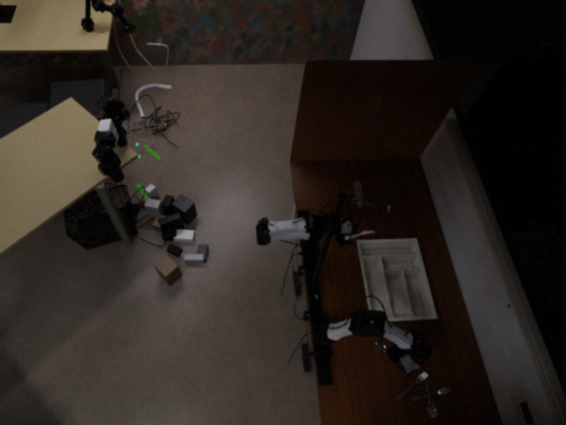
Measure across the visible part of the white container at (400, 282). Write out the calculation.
Real span: about 42.8 cm
Opposite edges: (389, 239), (404, 320)
Apparent span = sqrt((404 - 389)^2 + (320 - 239)^2) = 82 px
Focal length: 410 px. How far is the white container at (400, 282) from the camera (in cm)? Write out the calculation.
Distance = focal length * real span / apparent span = 410 * 42.8 / 82 = 214.0 cm
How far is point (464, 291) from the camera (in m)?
2.091
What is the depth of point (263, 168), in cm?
332.2
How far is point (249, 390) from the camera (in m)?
2.502
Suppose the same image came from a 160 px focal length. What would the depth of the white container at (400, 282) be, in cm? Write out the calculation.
Distance = focal length * real span / apparent span = 160 * 42.8 / 82 = 83.5 cm
